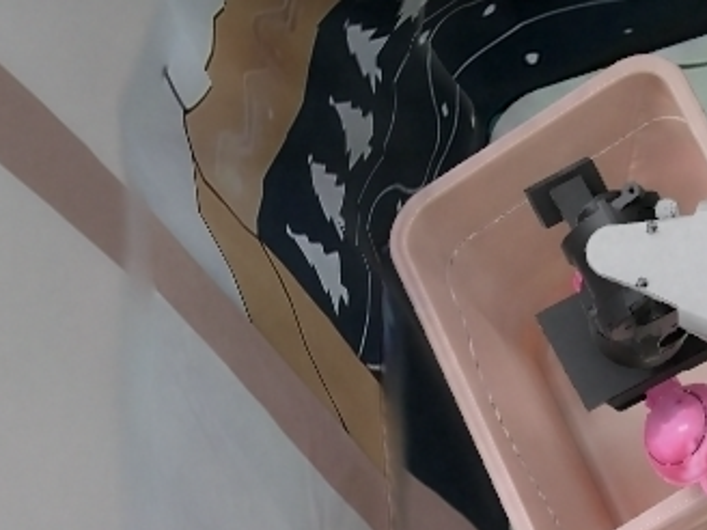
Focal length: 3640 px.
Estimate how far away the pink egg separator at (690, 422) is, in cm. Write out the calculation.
True size ≈ 6.0 cm
Edges: (690, 383), (690, 484)
Apparent size = 484 - 383 = 101 px
Depth = focal length * true size / apparent size = 3640 * 6.0 / 101 = 216.2 cm
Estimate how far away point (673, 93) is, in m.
2.326
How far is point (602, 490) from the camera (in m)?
2.432
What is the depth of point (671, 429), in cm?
212.8
